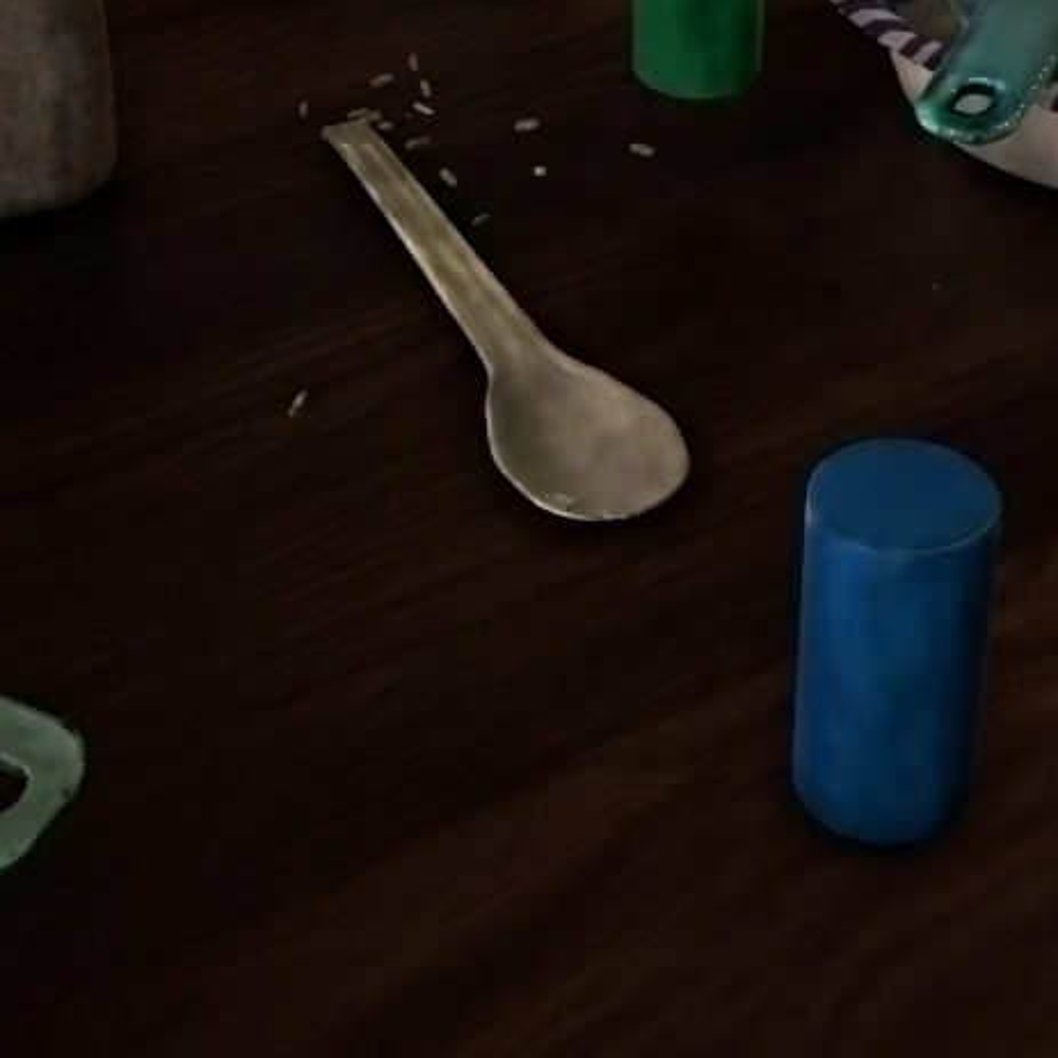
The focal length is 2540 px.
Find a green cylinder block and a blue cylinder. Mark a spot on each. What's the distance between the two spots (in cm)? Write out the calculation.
Green cylinder block: pixel (672, 53), depth: about 55.8 cm
Blue cylinder: pixel (922, 563), depth: about 37.6 cm
Gap across the image: about 9.2 cm
Depth gap = 55.8 - 37.6 = 18.2 cm
Straight-line distance = sqrt(gap across the image^2 + depth gap^2) = sqrt(9.2^2 + 18.2^2) = 20.4 cm
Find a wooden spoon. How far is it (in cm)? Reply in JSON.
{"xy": [592, 458], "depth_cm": 48.8}
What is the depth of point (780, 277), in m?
0.545
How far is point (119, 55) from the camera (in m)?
0.624
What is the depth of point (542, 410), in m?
0.500
